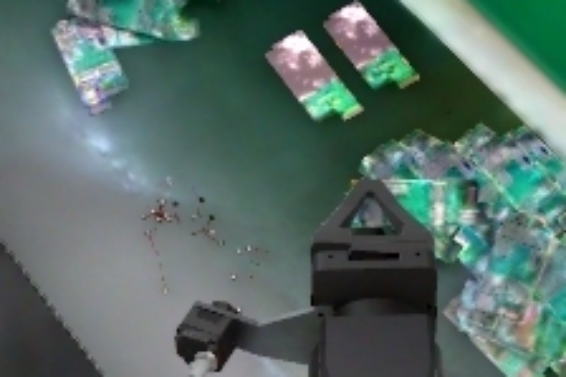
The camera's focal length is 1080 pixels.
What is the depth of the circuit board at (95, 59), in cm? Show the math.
Actual size ~ 3.9 cm
Opposite edges: (69, 73), (113, 51)
Size in pixels = sqrt((113 - 69)**2 + (73 - 51)**2) = 49 px
Depth = focal length * actual size / size in pixels = 1080 * 3.9 / 49 = 86.0 cm
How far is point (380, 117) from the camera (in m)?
0.881
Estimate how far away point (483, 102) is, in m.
0.896
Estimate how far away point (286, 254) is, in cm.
81.6
